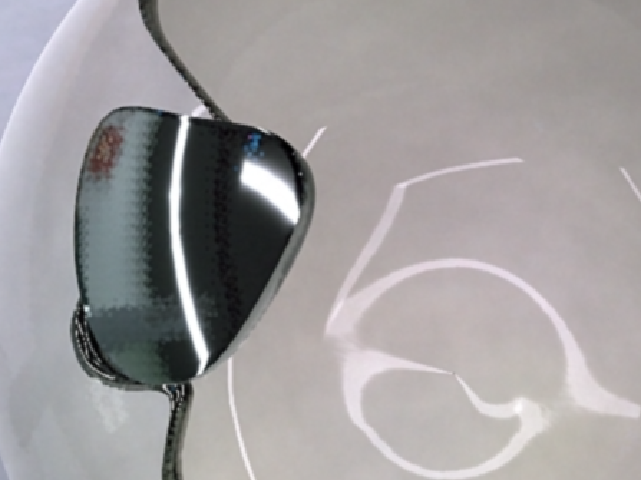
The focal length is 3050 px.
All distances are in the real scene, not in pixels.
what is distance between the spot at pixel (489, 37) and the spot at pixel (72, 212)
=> Roughly 112 mm.
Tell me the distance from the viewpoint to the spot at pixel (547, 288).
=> Roughly 497 mm.
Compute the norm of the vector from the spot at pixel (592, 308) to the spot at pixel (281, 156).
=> Roughly 115 mm.
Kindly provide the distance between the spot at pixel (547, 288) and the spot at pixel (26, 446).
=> Roughly 114 mm.
